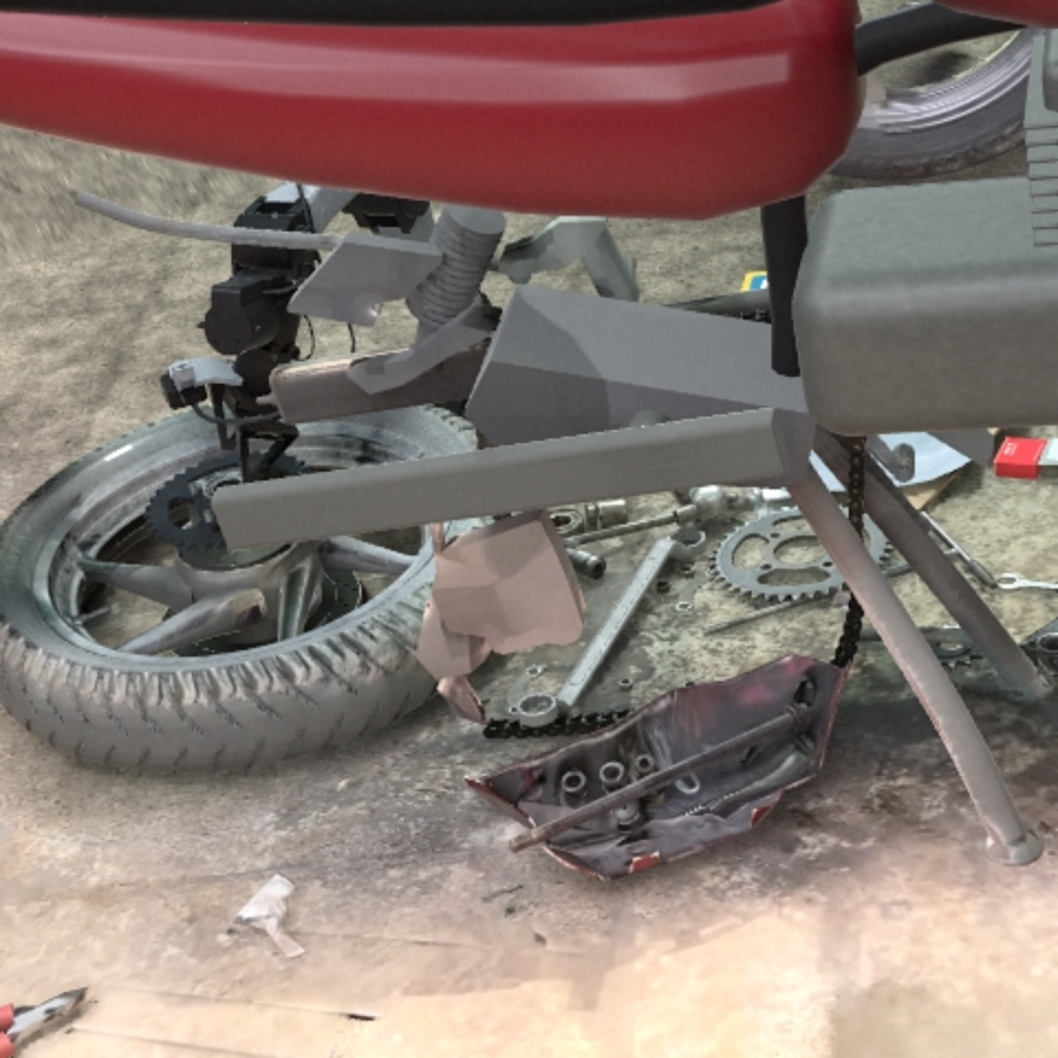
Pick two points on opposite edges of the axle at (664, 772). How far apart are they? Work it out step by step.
Physical size ~ 31.5 cm
Endpoints: (513, 837), (809, 712)
Size in the image = sqrt((809 - 513)**2 + (837 - 712)**2) = 321 px
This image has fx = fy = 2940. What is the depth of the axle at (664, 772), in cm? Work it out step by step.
Depth = focal length * physical size / size in the image = 2940 * 31.5 / 321 = 288.5 cm
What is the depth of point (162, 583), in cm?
321.2
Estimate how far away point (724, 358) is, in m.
2.622
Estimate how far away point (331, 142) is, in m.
2.440
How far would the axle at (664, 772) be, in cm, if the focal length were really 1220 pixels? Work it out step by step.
Depth = focal length * physical size / size in the image = 1220 * 31.5 / 321 = 119.7 cm
